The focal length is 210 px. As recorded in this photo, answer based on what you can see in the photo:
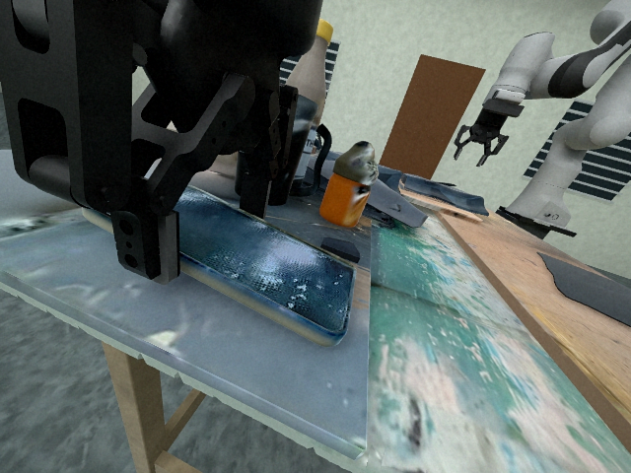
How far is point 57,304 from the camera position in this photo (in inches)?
3.66

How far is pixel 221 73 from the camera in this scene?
87mm

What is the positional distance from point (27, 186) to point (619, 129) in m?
1.292

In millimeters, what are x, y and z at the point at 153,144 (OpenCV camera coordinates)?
(-62, -35, 82)

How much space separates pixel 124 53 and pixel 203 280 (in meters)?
0.089

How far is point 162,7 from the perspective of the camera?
0.068m

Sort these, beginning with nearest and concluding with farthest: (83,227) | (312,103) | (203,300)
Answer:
(203,300)
(83,227)
(312,103)

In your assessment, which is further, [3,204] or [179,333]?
[3,204]

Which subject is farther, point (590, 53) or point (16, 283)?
point (590, 53)

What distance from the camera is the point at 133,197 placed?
75 millimetres

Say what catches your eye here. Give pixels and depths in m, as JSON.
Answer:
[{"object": "smartphone", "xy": [230, 256], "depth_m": 0.123}, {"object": "dark grey sheet", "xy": [613, 300], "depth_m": 0.302}, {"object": "orange glue jar", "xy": [342, 210], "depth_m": 0.262}]

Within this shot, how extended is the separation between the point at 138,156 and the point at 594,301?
0.490 meters

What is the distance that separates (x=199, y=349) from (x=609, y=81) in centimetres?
133.6

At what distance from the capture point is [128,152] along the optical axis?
0.063 metres

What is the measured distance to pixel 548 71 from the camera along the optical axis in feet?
1.909

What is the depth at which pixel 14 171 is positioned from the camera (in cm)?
16.4

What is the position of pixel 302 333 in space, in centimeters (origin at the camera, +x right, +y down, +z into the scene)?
(-0.7, 4.8, 10.5)

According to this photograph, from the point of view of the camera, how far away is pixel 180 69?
0.073 metres
